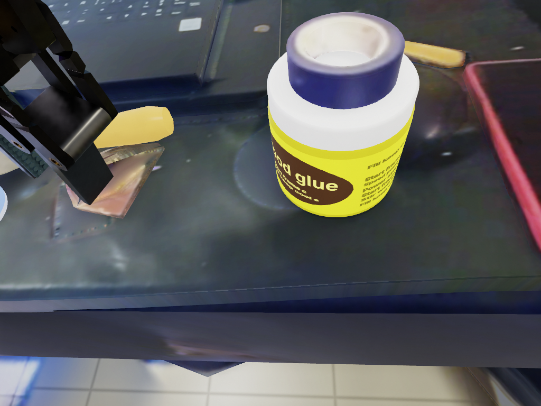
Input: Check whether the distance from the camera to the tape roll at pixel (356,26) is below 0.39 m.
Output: Yep
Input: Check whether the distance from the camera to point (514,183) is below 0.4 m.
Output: Yep
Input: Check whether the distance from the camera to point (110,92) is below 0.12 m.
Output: Nope
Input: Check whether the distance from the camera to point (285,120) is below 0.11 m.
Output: Nope
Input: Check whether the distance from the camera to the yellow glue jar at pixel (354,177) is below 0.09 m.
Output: Nope
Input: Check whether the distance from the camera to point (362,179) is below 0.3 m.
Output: Yep
